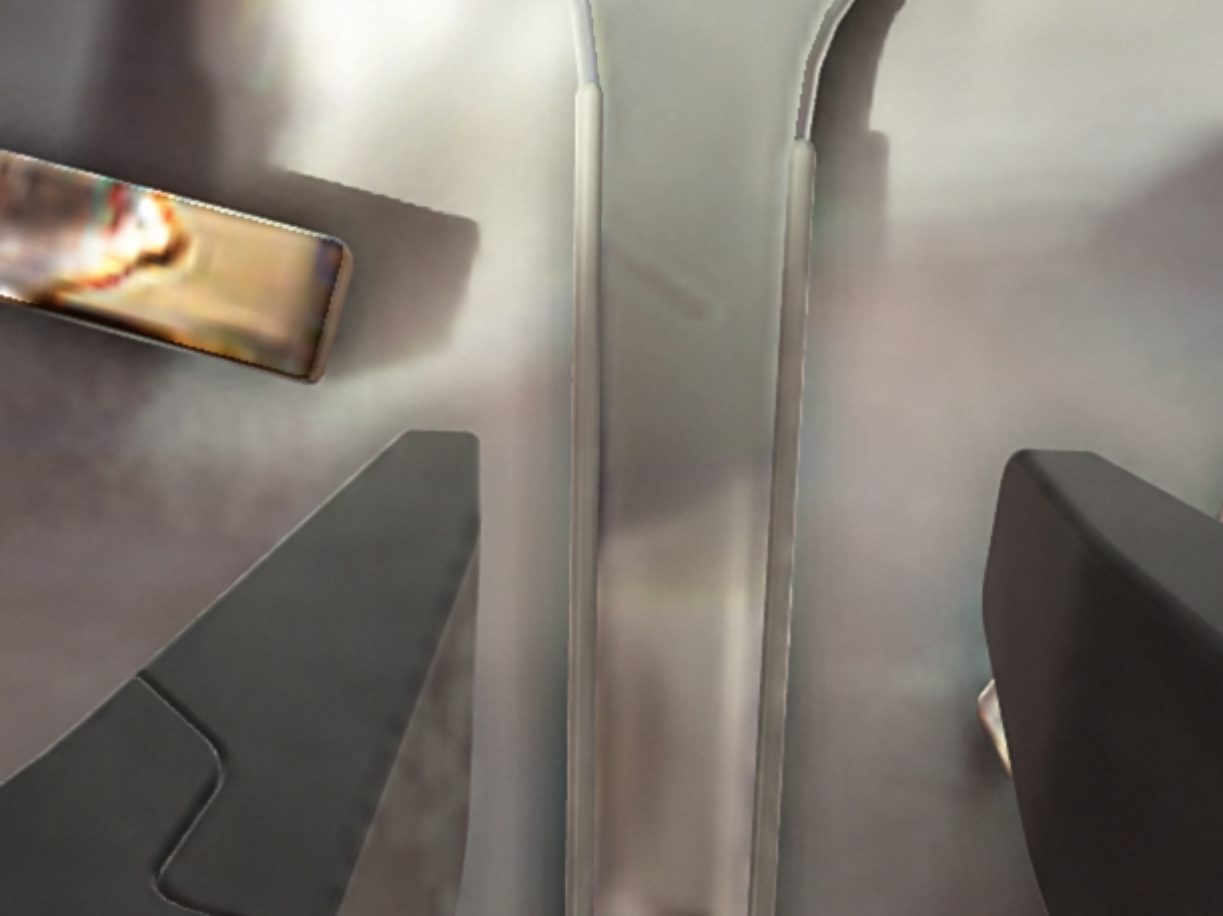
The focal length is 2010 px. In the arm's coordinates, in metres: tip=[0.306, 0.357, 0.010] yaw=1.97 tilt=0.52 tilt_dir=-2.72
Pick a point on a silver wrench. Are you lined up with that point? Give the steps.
Silver wrench: at (708, 427)
Spot straight below the gripper: (702, 527)
Gap right in the image ~ 0.000 m
Gap up in the image ~ 0.005 m
Image right, in the arm's axes = (cos(yaw), sin(yaw)) = (cos(1.97), sin(1.97)) = (-0.389, 0.921)
Image up, in the arm's axes = (-sin(yaw), cos(yaw)) = (-0.921, -0.389)
Move = gap right * image right + gap up * image up = 0.000 * (-0.389, 0.921) + 0.005 * (-0.921, -0.389) = (-0.005, -0.002) m
New position = tip + move = (0.306, 0.357) + (-0.005, -0.002) = (0.301, 0.355) m
Length of the move = sqrt((-0.005)**2 + (-0.002)**2) = 0.005 m
Lined up (within 0.02 m)? 0.005 < 0.02, so yes
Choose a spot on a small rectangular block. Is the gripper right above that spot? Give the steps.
Small rectangular block: at (297, 287)
Spot straight below the gripper: (702, 527)
Gap right in the image ~ -0.025 m
Gap up in the image ~ 0.014 m
Image right, in the arm's axes = (cos(yaw), sin(yaw)) = (cos(1.97), sin(1.97)) = (-0.389, 0.921)
Image up, in the arm's axes = (-sin(yaw), cos(yaw)) = (-0.921, -0.389)
Move = gap right * image right + gap up * image up = -0.025 * (-0.389, 0.921) + 0.014 * (-0.921, -0.389) = (-0.003, -0.028) m
New position = tip + move = (0.306, 0.357) + (-0.003, -0.028) = (0.303, 0.329) m
Length of the move = sqrt((-0.003)**2 + (-0.028)**2) = 0.028 m
Lined up (within 0.02 m)? 0.028 >= 0.02, so no
